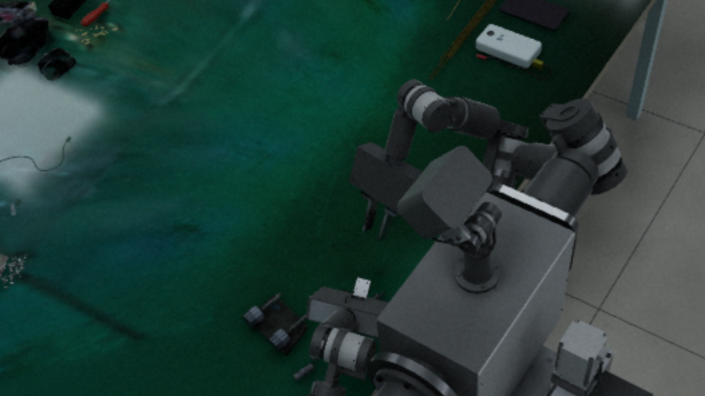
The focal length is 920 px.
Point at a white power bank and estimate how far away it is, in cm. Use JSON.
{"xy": [490, 39], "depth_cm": 226.6}
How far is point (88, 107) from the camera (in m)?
2.30
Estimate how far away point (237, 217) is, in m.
2.06
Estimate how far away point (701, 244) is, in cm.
280.1
